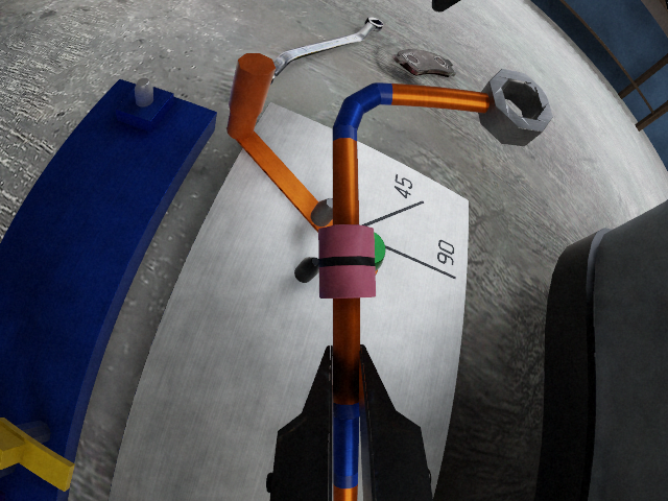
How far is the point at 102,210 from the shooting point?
0.165 m

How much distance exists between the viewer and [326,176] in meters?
0.237

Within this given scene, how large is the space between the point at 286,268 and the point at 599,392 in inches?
9.12

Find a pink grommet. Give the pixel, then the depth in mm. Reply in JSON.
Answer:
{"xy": [340, 280], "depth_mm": 87}

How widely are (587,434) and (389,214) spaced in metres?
0.222

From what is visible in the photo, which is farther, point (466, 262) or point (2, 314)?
point (466, 262)

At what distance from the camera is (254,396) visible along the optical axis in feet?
0.538

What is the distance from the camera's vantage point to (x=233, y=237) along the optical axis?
19.3 centimetres

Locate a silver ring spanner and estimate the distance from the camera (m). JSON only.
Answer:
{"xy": [285, 62], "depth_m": 0.281}

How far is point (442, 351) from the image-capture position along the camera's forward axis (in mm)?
220

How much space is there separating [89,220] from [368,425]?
0.190 m

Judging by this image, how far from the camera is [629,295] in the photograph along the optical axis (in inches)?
6.35

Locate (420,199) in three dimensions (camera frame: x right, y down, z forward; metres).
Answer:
(0.072, -0.042, 0.265)

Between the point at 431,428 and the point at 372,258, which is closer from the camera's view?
the point at 372,258

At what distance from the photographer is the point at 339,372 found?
0.089 m

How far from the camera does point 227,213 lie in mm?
197

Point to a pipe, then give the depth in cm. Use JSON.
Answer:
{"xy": [472, 100], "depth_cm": 10.1}

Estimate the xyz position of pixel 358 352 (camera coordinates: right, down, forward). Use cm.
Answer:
(0.7, 2.9, 9.1)

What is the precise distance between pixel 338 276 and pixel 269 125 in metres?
0.187

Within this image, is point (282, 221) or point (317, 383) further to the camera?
point (282, 221)
